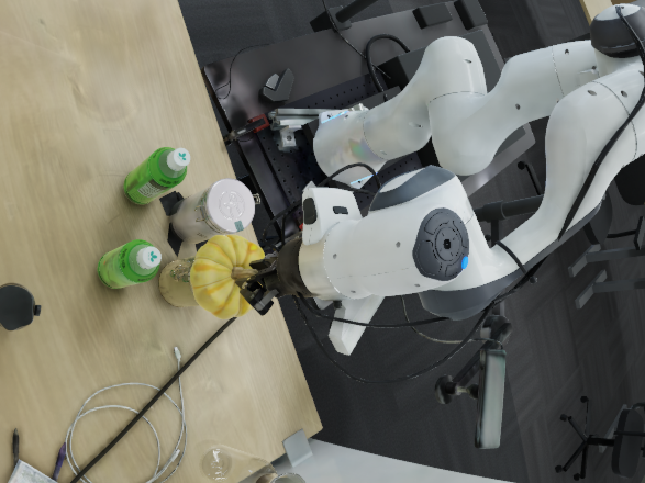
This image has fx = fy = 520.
the green bottle located at <152, 170> / point <7, 369> distance (cm)	41
direct distance the clear container located at <231, 475>–the pale pink canister located at <200, 222> (cm)	43
distance from point <87, 449> to point <263, 333> (cm)	42
the green bottle located at <152, 170> depth from viewpoint (cm)	79
depth at the clear container located at <231, 475> (cm)	81
